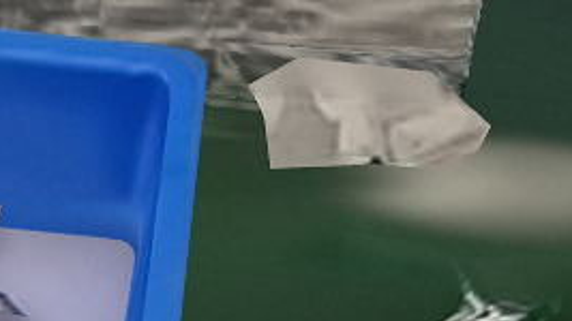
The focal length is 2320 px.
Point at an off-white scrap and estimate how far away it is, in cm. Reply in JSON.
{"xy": [326, 116], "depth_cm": 125.5}
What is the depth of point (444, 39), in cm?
123.4
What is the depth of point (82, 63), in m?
0.892
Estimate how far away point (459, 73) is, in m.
1.250
